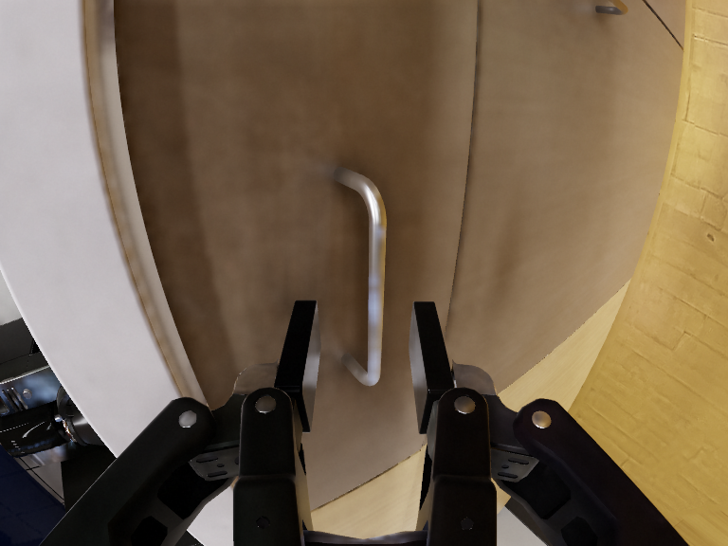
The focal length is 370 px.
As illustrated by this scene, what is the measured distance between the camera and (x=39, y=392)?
0.39 meters

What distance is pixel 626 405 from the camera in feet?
2.42

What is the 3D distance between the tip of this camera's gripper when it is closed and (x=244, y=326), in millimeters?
58

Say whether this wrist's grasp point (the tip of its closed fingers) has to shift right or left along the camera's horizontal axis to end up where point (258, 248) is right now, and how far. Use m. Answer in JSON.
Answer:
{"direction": "left", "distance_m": 0.041}

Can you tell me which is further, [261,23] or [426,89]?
[426,89]

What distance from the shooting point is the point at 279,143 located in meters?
0.12

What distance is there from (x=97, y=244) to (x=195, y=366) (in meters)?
0.08

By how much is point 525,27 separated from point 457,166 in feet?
0.32

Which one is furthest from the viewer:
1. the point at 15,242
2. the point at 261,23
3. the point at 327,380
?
the point at 327,380

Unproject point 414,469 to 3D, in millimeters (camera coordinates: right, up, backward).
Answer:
(52, -201, -336)

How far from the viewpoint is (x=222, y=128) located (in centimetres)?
10.9

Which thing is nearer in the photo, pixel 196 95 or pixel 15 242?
pixel 15 242

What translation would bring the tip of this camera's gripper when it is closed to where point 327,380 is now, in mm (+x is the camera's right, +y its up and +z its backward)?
(-20, -43, -72)

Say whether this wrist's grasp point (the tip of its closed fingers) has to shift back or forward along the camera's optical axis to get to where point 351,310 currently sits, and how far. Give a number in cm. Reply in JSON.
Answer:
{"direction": "forward", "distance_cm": 5.8}

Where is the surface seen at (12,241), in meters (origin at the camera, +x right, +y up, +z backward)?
(-0.087, 0.008, -0.061)

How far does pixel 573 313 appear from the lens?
0.41 metres

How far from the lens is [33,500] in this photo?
0.58 metres

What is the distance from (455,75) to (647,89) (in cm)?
34.9

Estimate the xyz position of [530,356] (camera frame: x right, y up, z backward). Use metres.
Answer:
(0.188, -0.095, -0.379)

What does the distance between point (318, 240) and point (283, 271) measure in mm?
19

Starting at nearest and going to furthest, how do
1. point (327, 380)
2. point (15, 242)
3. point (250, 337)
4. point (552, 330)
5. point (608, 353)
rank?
point (15, 242), point (250, 337), point (327, 380), point (552, 330), point (608, 353)

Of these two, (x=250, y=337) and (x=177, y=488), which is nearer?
(x=177, y=488)

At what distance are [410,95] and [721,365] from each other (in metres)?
0.87

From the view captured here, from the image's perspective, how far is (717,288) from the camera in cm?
49.4

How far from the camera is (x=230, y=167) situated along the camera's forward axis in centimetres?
11.7

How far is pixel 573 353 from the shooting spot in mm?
513

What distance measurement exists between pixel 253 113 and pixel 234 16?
0.04 m
